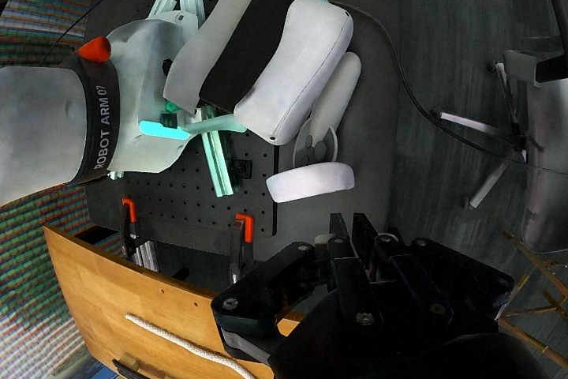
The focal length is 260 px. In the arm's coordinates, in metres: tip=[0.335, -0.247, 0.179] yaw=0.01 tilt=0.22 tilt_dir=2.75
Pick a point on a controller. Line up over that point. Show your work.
Controller: at (322, 144)
Where the gripper would land: (348, 188)
Gap right in the image ≈ -0.027 m
Gap up in the image ≈ 0.051 m
Image right, in the arm's axes = (cos(yaw), sin(yaw)) = (cos(0.01), sin(0.01)) = (1.000, 0.010)
Image up, in the arm's axes = (-sin(yaw), cos(yaw)) = (-0.010, 1.000)
Move = gap right * image right + gap up * image up = -0.027 * (1.000, 0.010) + 0.051 * (-0.010, 1.000) = (-0.028, 0.051) m
Goal = tip + move = (0.335, -0.247) + (-0.028, 0.051) = (0.307, -0.196) m
Distance to move = sqrt((-0.028)^2 + 0.051^2) = 0.058 m
Lined up already (within 0.02 m)? 0.058 >= 0.02, so no
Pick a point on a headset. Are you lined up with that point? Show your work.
Headset: at (305, 38)
Where the gripper would land: (348, 188)
Gap right in the image ≈ -0.036 m
Gap up in the image ≈ 0.149 m
Image right, in the arm's axes = (cos(yaw), sin(yaw)) = (cos(0.01), sin(0.01)) = (1.000, 0.010)
Image up, in the arm's axes = (-sin(yaw), cos(yaw)) = (-0.010, 1.000)
Move = gap right * image right + gap up * image up = -0.036 * (1.000, 0.010) + 0.149 * (-0.010, 1.000) = (-0.037, 0.149) m
Goal = tip + move = (0.335, -0.247) + (-0.037, 0.149) = (0.298, -0.098) m
Distance to move = sqrt((-0.037)^2 + 0.149^2) = 0.154 m
Lined up (within 0.02 m)? 0.154 >= 0.02, so no
